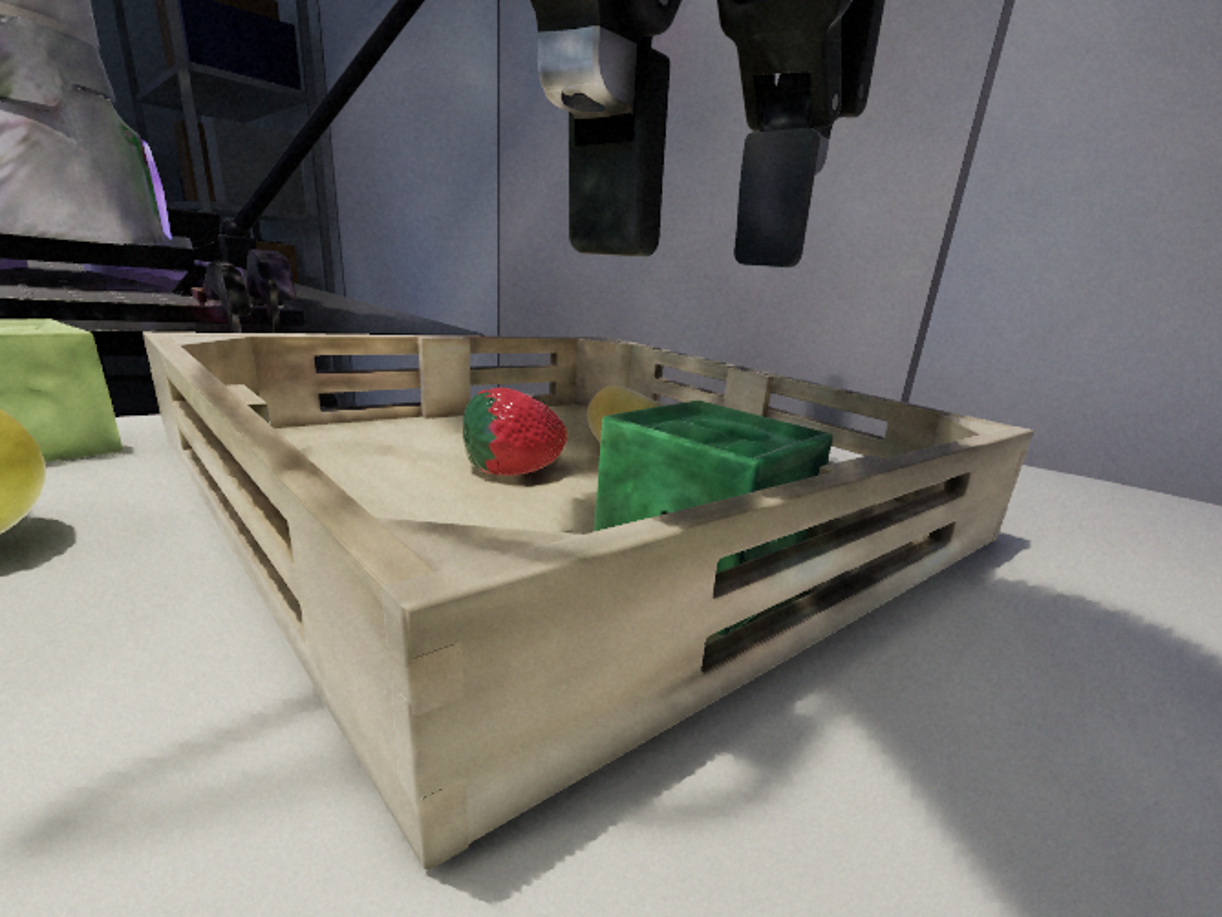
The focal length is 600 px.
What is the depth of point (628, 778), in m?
0.129
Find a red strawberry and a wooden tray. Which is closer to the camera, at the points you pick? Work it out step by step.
Red strawberry: pixel (514, 429), depth ≈ 26.8 cm
Wooden tray: pixel (449, 623), depth ≈ 9.0 cm
Comparison: 9.0 < 26.8
Closer: wooden tray
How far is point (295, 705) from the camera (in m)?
0.140
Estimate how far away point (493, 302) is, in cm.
176.3
